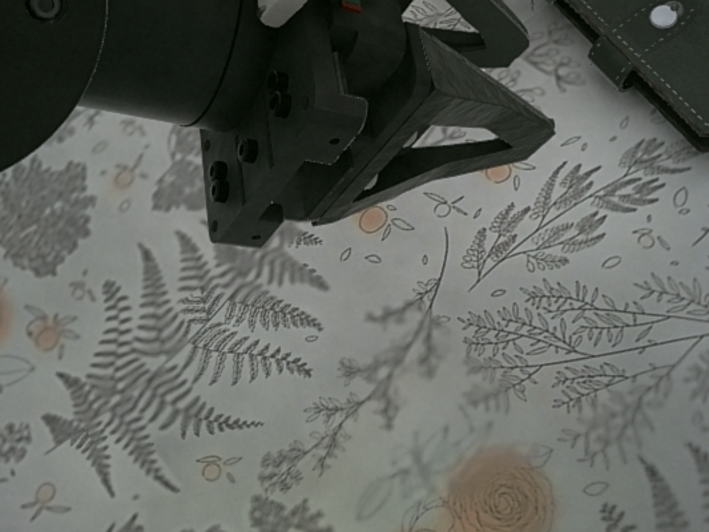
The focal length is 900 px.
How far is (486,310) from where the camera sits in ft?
1.208

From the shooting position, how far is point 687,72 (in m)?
0.363

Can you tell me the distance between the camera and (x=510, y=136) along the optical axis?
264mm

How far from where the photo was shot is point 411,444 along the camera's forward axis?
356 mm

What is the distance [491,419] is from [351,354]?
0.206 ft

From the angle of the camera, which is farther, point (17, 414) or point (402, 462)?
point (17, 414)

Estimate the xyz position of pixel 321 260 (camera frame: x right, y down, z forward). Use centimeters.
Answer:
(-1.4, -0.3, 39.0)

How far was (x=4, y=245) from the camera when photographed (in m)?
0.424

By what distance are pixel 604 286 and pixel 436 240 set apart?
0.071 m

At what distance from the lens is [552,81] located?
0.397 metres

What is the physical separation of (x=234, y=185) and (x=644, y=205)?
0.673ft

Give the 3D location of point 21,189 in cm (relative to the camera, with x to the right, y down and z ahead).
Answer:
(-16.0, -3.7, 43.2)

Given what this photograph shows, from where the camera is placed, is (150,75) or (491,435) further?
(491,435)

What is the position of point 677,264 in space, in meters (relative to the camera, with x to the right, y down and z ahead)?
(0.129, -0.001, 0.360)

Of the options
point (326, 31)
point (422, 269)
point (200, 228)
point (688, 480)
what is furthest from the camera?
point (200, 228)

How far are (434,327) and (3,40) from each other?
0.867 feet

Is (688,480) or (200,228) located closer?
(688,480)

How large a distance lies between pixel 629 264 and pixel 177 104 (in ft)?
0.703

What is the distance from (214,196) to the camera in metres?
0.232

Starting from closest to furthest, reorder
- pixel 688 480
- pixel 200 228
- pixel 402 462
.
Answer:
pixel 688 480 < pixel 402 462 < pixel 200 228

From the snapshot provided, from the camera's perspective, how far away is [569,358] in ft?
1.166

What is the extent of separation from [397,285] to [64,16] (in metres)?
0.262

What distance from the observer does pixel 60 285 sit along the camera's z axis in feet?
1.347
